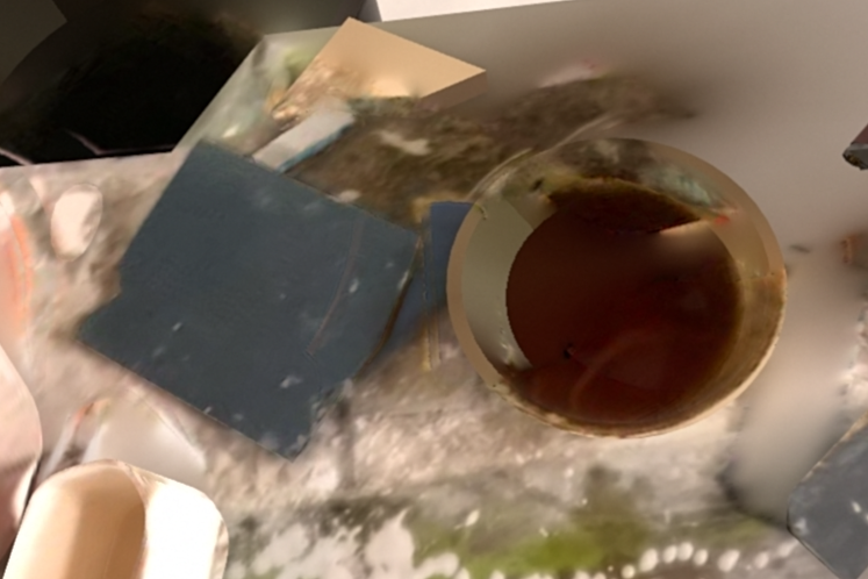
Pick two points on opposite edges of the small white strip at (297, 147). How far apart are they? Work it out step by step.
True span ≈ 6.1 cm
Opposite edges: (269, 167), (350, 113)
Span in the image = √((350 - 269)² + (167 - 113)²) = 97 px
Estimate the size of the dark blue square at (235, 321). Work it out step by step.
True span ≈ 14.5 cm
Opposite edges: (189, 404), (312, 187)
Span in the image = √((312 - 189)² + (404 - 187)²) = 249 px
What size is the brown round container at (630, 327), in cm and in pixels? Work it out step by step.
True span ≈ 17.4 cm
Opposite edges: (446, 288), (786, 288)
Span in the image = 786 - 446 = 340 px
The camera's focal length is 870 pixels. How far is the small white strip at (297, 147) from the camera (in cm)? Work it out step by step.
Distance from the camera = focal length × true span / span in the image = 870 × 6.1 / 97 = 54.7 cm
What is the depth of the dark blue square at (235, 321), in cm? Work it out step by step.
Distance from the camera = focal length × true span / span in the image = 870 × 14.5 / 249 = 50.7 cm
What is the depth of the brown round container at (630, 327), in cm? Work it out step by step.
Distance from the camera = focal length × true span / span in the image = 870 × 17.4 / 340 = 44.5 cm
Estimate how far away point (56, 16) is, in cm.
102.1
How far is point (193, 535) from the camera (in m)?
0.39
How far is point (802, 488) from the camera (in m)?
0.43
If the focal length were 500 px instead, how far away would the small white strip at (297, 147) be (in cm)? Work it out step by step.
Distance from the camera = focal length × true span / span in the image = 500 × 6.1 / 97 = 31.4 cm
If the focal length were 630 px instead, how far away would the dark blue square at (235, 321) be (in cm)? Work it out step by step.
Distance from the camera = focal length × true span / span in the image = 630 × 14.5 / 249 = 36.7 cm
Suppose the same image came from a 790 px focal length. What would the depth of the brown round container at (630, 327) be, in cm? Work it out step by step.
Distance from the camera = focal length × true span / span in the image = 790 × 17.4 / 340 = 40.4 cm
